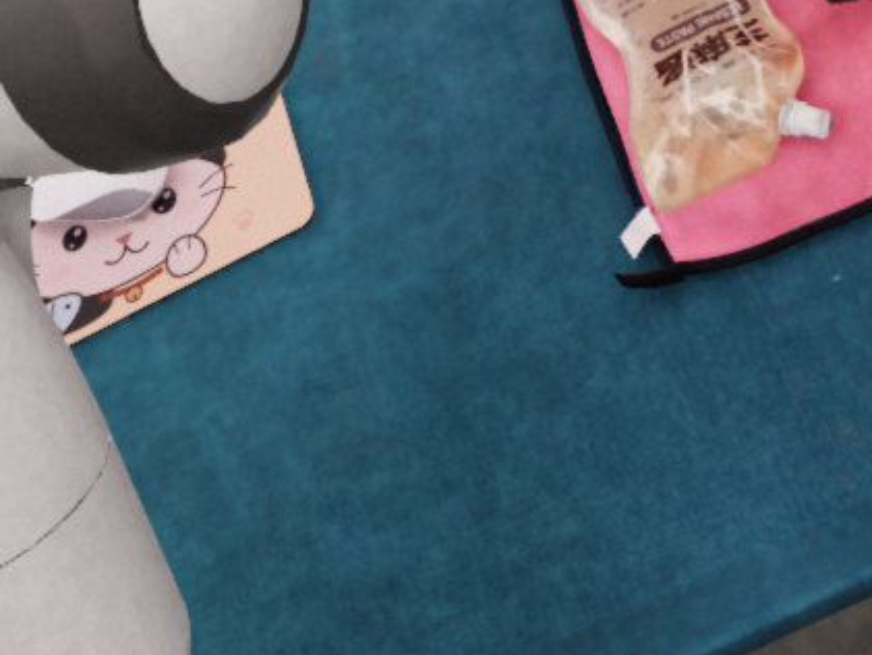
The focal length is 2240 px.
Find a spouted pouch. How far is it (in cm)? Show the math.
Pixel: (732, 63)
Opposite edges: (627, 73), (774, 17)
Size in the image = √((774 - 627)² + (73 - 17)²) = 157 px
Actual size ≈ 8.7 cm
Distance = focal length × actual size / size in the image = 2240 × 8.7 / 157 = 124.1 cm
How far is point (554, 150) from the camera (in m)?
1.261
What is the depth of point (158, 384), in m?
1.281
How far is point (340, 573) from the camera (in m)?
1.181
